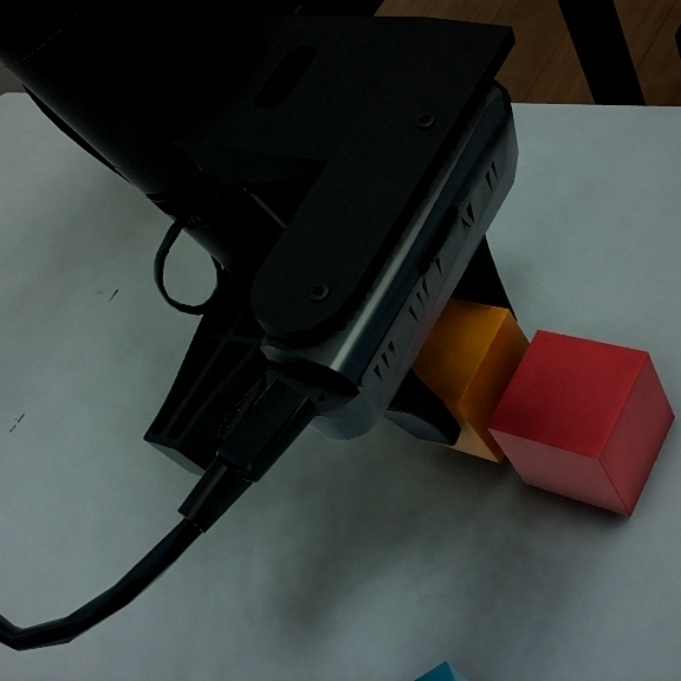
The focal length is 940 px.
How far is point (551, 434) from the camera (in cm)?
29.1
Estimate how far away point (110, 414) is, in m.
0.46
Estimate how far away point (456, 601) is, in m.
0.32
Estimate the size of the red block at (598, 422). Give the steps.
Physical size ≈ 5.6 cm
Edges: (509, 383), (660, 450)
Size in pixels = sqrt((660 - 509)^2 + (450 - 383)^2) = 165 px
